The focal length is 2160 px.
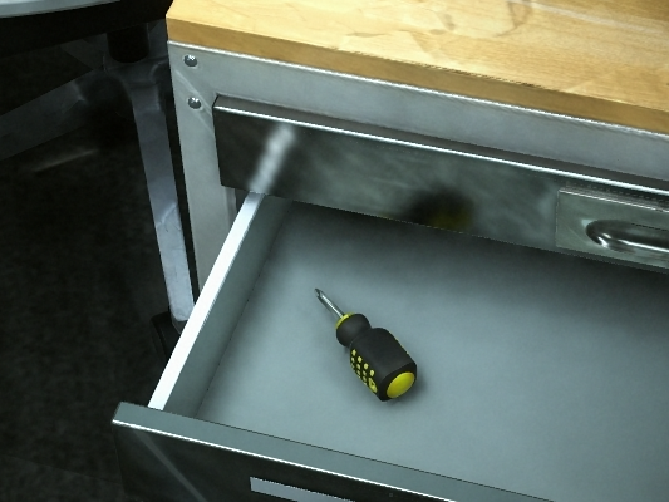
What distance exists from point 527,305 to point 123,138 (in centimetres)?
115.0

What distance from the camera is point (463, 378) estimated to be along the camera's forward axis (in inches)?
54.74

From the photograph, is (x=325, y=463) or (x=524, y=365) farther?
(x=524, y=365)

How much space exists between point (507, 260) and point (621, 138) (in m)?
0.198

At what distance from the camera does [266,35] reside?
1312 mm

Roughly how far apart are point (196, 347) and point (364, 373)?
0.109m

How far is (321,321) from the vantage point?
1.427 meters

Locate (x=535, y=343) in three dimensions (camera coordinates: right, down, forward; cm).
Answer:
(13.1, 6.0, 140.8)

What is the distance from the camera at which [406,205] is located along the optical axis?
136.7 cm

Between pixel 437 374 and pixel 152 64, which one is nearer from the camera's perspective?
pixel 437 374

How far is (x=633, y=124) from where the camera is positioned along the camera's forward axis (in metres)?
1.272

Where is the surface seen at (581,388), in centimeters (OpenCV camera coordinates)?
(15.8, 8.8, 138.1)

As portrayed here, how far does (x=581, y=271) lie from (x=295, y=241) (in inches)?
7.70

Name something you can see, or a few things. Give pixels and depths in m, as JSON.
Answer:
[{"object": "drawer", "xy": [383, 157], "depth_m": 1.340}]

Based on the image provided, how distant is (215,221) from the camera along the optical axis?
1.454 m

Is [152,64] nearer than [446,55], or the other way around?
[446,55]

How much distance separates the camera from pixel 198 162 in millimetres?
1414

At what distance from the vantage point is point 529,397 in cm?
137.8
